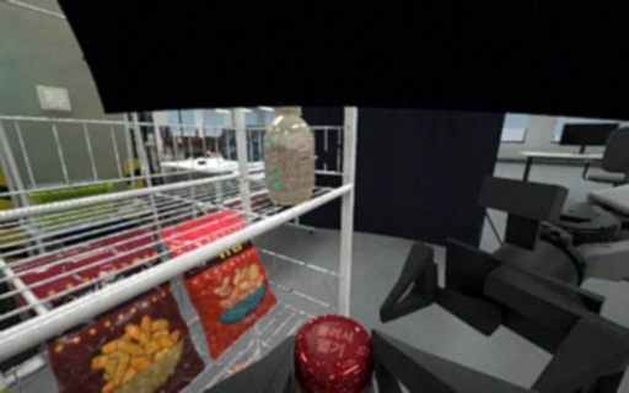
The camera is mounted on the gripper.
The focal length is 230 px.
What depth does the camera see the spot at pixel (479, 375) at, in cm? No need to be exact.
About 6 cm from the camera.

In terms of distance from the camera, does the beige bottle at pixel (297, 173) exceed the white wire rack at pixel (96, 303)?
Yep

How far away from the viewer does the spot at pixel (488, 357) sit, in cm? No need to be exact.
Depth: 104 cm.

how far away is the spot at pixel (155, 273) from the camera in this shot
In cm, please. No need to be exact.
13 cm, roughly.

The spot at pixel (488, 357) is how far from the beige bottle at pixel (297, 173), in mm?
They're about 1329 mm apart.

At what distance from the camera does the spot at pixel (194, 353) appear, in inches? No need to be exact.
The camera is 14 in from the spot at pixel (194, 353).

